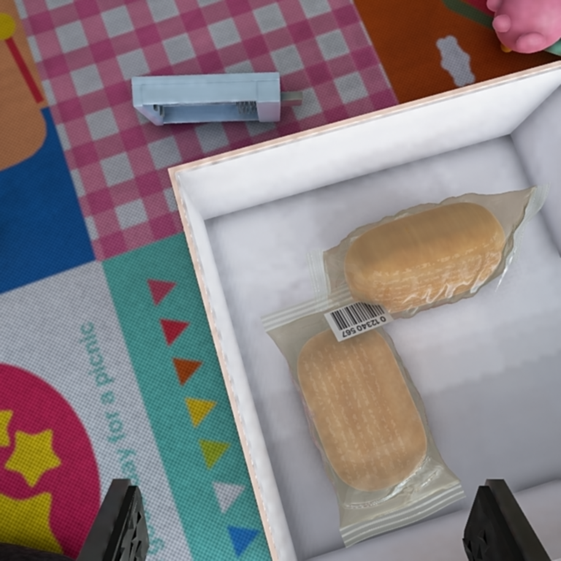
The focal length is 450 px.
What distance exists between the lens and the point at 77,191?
258 millimetres

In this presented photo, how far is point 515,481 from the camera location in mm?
226

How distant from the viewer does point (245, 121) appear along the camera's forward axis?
0.869 feet

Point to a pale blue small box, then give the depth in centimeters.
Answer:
[207,105], 26.0 centimeters

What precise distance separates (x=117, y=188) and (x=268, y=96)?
0.335 ft

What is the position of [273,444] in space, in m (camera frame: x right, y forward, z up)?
(-0.004, 0.229, -0.083)

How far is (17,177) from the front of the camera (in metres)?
0.259

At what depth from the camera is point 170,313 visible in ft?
0.803

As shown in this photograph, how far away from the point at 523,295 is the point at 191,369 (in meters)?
0.180

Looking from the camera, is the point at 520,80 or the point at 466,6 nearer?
the point at 520,80

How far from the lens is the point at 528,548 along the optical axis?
0.302 feet

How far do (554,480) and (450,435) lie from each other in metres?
0.055

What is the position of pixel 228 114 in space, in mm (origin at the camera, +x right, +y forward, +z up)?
(-30, 260, 95)

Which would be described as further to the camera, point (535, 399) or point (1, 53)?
point (1, 53)

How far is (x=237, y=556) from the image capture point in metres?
0.223

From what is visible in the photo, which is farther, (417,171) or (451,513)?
(417,171)

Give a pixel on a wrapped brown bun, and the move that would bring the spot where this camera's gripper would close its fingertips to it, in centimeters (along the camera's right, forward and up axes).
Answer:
(364, 376), offset (3.0, 8.7, 1.6)

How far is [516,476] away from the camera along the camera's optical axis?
226 millimetres

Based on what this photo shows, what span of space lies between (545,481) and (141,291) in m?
0.229
